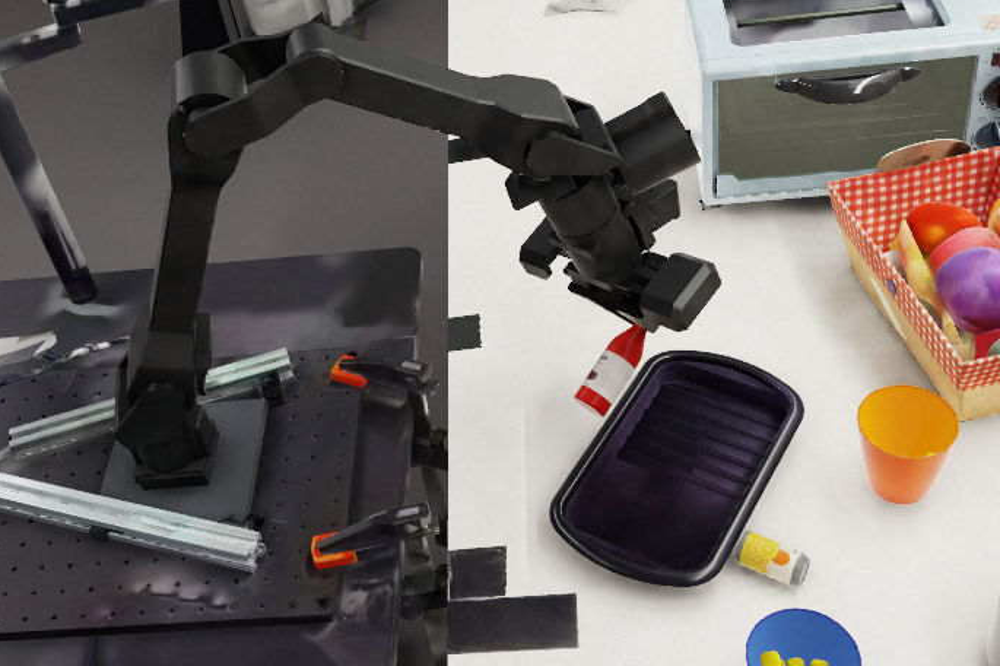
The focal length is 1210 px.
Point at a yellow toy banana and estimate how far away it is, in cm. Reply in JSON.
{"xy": [920, 272], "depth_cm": 111.4}
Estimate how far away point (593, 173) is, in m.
0.92
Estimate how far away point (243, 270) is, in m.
1.34
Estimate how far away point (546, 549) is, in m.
1.04
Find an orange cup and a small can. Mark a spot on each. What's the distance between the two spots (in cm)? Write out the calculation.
Orange cup: pixel (886, 414), depth ≈ 102.7 cm
Small can: pixel (780, 567), depth ≈ 96.2 cm
Gap across the image ≈ 15.7 cm
Depth gap = 102.7 − 96.2 = 6.5 cm
Total distance = √(gap across the image² + depth gap²) = √(15.7² + 6.5²) = 17.0 cm
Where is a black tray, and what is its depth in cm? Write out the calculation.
Location: (615, 511)
Edge pixels: (602, 425), (754, 507)
Size in the image = √((754 − 602)² + (507 − 425)²) = 173 px
Actual size ≈ 15.2 cm
Distance = focal length × actual size ÷ size in the image = 1210 × 15.2 ÷ 173 = 106.3 cm
